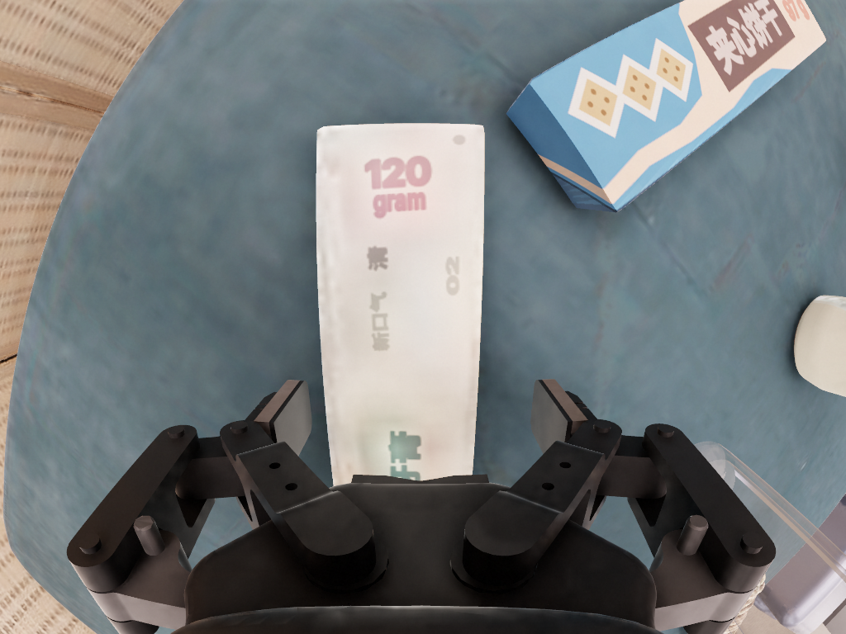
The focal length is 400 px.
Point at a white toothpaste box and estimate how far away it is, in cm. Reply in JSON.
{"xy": [381, 292], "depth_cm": 13.7}
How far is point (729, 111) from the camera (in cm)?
11.9
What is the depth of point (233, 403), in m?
0.191
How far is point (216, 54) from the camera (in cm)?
15.1
